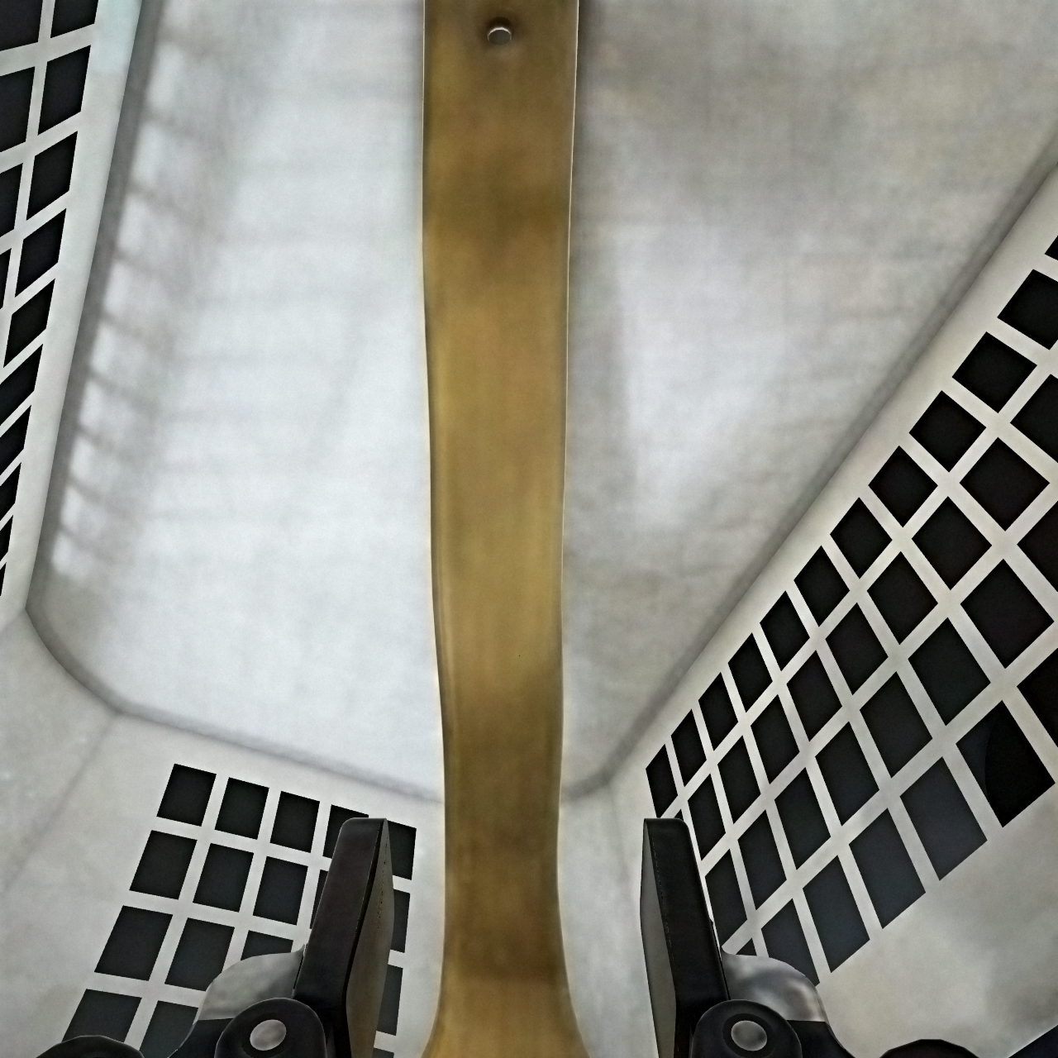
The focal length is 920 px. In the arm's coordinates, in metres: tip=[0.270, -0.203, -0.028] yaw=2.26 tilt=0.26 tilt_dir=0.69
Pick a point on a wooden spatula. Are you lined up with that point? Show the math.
Wooden spatula: pixel (509, 983)
Spot straight below the gripper: (515, 802)
Offset right in the image ≈ -0.001 m
Offset up in the image ≈ -0.031 m
Image right, in the arm's axes = (cos(yaw), sin(yaw)) = (cos(2.26), sin(2.26)) = (-0.636, 0.772)
Image up, in the arm's axes = (-sin(yaw), cos(yaw)) = (-0.772, -0.636)
Move = offset right · image right + offset up · image up = -0.001 · (-0.636, 0.772) + (-0.031) · (-0.772, -0.636) = (0.025, 0.019) m
Target = tip + move = (0.270, -0.203) + (0.025, 0.019) = (0.295, -0.184) m
Distance to move = √(0.025² + 0.019²) = 0.031 m
Lined up (within 0.02 m)? 0.031 ≥ 0.02, so no
